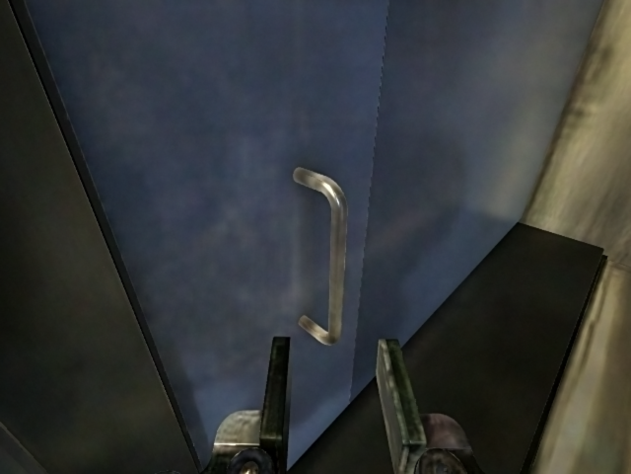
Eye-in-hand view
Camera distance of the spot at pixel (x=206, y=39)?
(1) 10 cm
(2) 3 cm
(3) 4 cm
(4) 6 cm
(1)

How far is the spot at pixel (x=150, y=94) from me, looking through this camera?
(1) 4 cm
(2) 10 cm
(2)

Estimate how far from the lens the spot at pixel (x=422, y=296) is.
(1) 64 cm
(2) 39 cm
(2)

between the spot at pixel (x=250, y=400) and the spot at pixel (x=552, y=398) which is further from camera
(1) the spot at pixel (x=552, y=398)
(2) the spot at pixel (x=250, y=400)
(1)

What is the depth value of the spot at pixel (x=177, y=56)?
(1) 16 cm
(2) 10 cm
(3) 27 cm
(2)

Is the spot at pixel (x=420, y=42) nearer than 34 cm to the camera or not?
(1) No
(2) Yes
(2)

